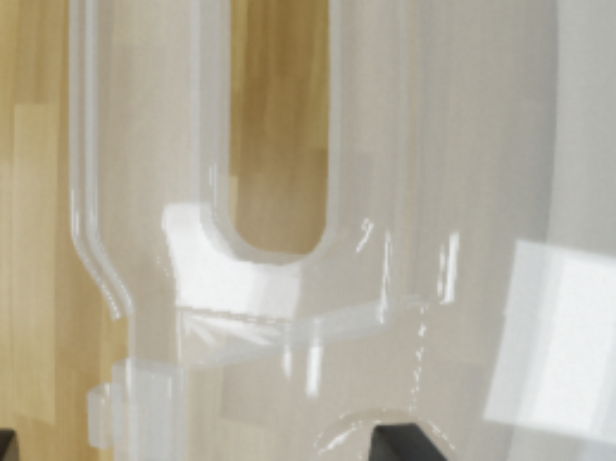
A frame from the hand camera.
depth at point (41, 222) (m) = 0.284
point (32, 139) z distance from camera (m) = 0.280
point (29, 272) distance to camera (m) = 0.289
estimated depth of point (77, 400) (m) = 0.290
